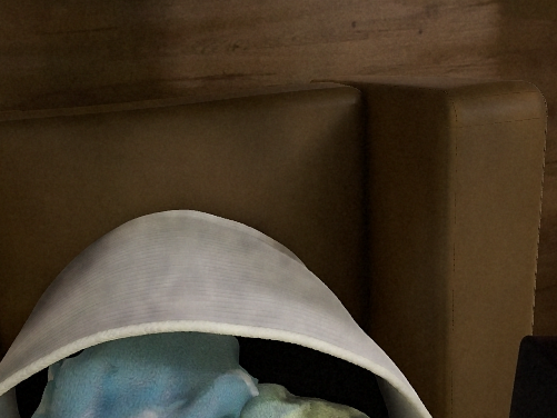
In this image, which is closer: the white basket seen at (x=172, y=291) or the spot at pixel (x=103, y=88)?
the white basket seen at (x=172, y=291)

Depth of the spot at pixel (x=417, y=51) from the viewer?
45.8 in

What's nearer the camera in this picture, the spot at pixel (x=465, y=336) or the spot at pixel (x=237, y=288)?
the spot at pixel (x=237, y=288)

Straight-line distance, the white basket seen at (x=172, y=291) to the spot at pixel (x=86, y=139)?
13.4 in

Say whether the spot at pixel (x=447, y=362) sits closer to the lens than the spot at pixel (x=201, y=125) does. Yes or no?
yes

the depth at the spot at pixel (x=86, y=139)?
26.1 in

